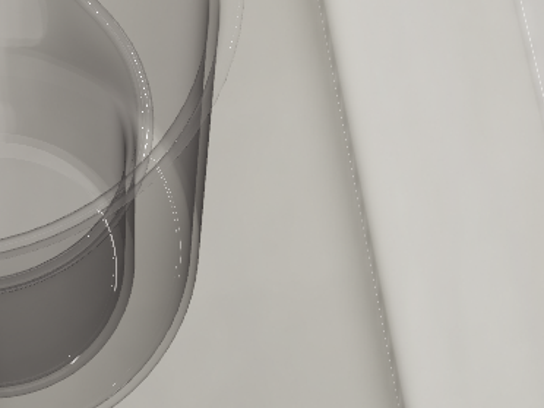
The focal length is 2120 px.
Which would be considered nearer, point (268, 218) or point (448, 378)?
point (448, 378)

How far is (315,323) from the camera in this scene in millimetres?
334

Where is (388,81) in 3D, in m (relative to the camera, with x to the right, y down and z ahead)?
(0.017, -0.018, 0.310)

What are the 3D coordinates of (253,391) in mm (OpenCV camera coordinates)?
(-3, 29, 329)

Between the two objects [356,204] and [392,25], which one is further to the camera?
[356,204]

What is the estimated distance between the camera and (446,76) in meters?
0.273

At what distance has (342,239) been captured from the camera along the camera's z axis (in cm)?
33.9

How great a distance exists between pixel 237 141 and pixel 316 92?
0.051 feet

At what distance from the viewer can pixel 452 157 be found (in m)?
0.275

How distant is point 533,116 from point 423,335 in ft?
0.263

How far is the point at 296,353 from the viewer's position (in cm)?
33.2

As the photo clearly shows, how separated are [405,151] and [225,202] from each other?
0.045m

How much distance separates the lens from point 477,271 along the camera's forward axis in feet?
0.885

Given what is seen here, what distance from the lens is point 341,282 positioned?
0.336 m

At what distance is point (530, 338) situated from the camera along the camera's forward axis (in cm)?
24.8

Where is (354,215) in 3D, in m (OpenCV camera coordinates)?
(0.013, 0.002, 0.341)

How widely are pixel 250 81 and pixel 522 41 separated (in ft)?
0.386

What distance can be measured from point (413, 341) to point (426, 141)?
40 millimetres

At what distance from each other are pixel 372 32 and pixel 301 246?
0.040 metres

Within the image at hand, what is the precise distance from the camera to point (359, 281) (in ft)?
1.104
